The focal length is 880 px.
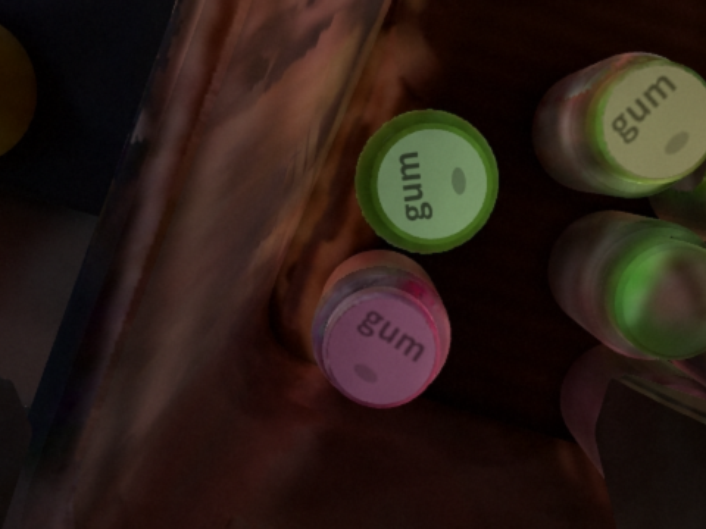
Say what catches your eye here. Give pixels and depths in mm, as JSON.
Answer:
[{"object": "small pink container", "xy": [340, 284], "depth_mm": 298}]

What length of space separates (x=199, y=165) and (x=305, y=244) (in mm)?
163

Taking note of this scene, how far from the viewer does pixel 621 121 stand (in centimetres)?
26.8

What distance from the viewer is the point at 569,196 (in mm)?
356

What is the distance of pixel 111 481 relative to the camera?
22.3 cm

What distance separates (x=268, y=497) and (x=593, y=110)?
155 mm

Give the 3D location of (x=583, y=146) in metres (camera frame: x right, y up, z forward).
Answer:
(0.075, 0.039, 0.286)

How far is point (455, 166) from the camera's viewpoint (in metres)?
0.270

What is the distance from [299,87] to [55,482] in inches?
4.99

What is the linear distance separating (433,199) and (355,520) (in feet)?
0.331

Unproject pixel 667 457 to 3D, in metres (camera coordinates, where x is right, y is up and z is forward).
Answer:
(0.032, -0.020, 0.089)

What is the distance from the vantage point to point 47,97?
0.367 metres

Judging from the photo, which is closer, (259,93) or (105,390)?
(105,390)

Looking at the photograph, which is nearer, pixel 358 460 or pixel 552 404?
pixel 358 460

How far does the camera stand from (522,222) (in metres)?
0.358

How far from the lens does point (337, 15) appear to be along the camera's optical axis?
266mm

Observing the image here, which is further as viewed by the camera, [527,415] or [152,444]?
[527,415]

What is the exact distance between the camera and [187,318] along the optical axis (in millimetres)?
243
